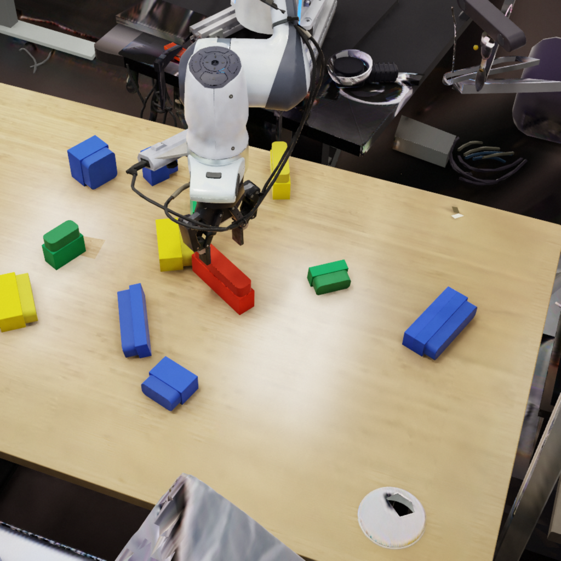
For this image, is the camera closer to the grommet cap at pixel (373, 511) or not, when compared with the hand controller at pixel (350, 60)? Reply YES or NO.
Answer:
YES
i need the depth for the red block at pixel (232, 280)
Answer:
~4.9 feet
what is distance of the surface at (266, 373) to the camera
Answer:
~4.8 feet
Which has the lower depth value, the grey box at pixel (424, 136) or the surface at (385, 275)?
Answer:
The surface at (385, 275)
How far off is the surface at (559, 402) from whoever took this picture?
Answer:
~3.7 feet
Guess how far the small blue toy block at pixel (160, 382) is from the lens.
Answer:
~4.6 feet
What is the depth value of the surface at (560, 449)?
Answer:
~3.8 feet
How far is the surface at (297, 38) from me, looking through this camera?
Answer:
~4.3 feet
